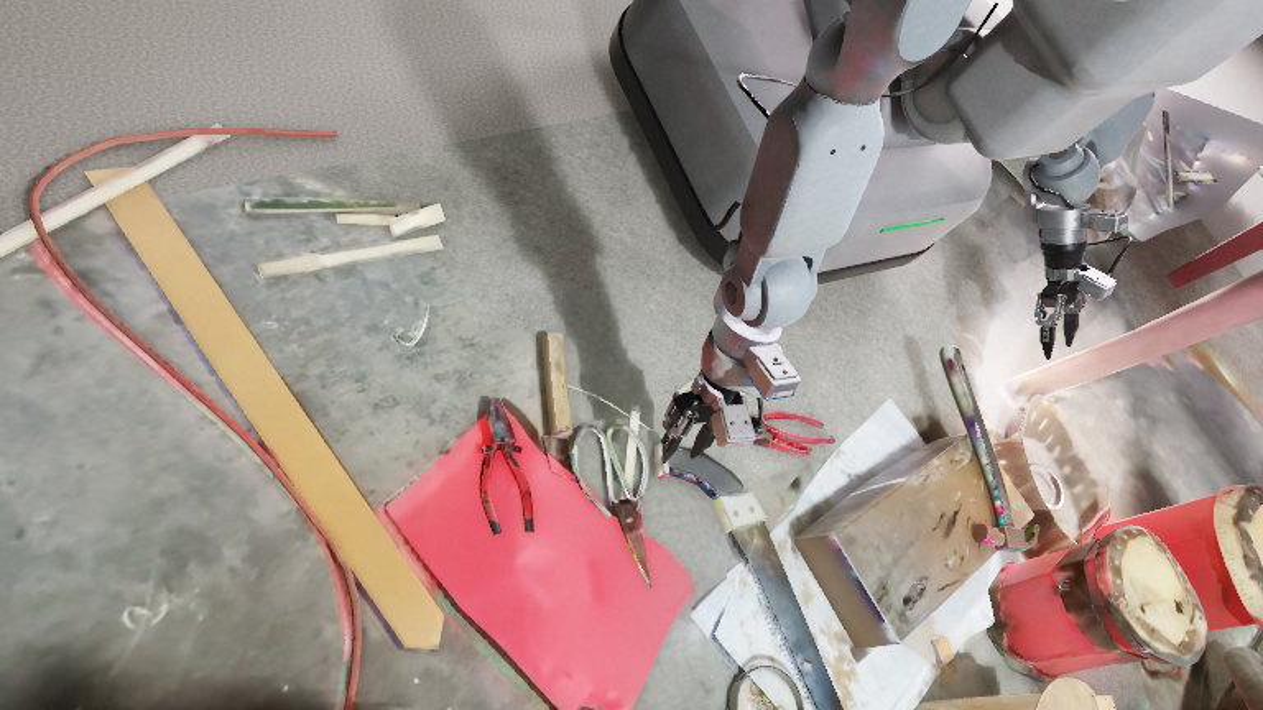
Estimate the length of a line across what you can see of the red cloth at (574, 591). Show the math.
True span ≈ 37.8 cm
Edges: (442, 455), (650, 668)
Span in the image = sqrt((650 - 442)^2 + (668 - 455)^2) = 298 px
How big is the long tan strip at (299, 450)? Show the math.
True span ≈ 67.2 cm
Edges: (124, 194), (435, 649)
Span in the image = sqrt((435 - 124)^2 + (649 - 194)^2) = 551 px
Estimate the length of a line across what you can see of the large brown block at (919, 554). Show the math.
True span ≈ 21.3 cm
Edges: (872, 478), (947, 598)
Span in the image = sqrt((947 - 872)^2 + (598 - 478)^2) = 142 px
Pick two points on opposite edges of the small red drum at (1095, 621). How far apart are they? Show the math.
True span ≈ 18.6 cm
Edges: (1086, 542), (1101, 667)
Span in the image = sqrt((1101 - 1086)^2 + (667 - 542)^2) = 126 px
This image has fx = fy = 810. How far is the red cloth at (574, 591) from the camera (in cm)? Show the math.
Distance from the camera = focal length * true span / span in the image = 810 * 37.8 / 298 = 102.7 cm
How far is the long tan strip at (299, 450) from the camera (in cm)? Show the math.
Distance from the camera = focal length * true span / span in the image = 810 * 67.2 / 551 = 98.8 cm
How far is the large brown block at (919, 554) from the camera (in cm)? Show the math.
Distance from the camera = focal length * true span / span in the image = 810 * 21.3 / 142 = 121.5 cm
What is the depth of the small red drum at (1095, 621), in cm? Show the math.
Distance from the camera = focal length * true span / span in the image = 810 * 18.6 / 126 = 119.6 cm
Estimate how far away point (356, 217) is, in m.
1.123
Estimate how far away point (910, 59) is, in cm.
64.0
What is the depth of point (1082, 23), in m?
0.908
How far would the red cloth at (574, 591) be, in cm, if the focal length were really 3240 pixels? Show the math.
Distance from the camera = focal length * true span / span in the image = 3240 * 37.8 / 298 = 411.0 cm
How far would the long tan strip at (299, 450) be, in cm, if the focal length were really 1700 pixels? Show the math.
Distance from the camera = focal length * true span / span in the image = 1700 * 67.2 / 551 = 207.3 cm
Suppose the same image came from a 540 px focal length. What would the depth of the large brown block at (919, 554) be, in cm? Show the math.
Distance from the camera = focal length * true span / span in the image = 540 * 21.3 / 142 = 81.0 cm
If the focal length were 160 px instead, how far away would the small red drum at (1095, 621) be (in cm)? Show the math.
Distance from the camera = focal length * true span / span in the image = 160 * 18.6 / 126 = 23.6 cm
